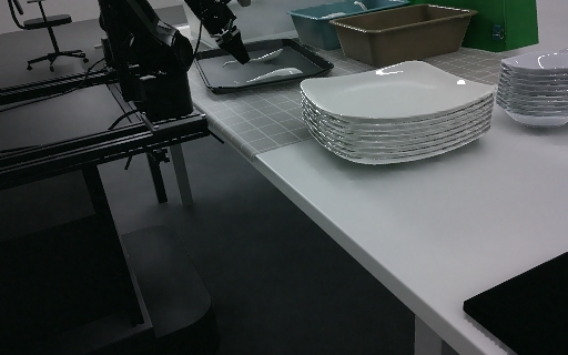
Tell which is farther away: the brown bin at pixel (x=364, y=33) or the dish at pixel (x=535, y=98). It would be the brown bin.
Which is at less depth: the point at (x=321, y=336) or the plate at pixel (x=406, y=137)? The plate at pixel (x=406, y=137) is in front.
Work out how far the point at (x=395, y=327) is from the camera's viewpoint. Its depth is about 141.4cm.
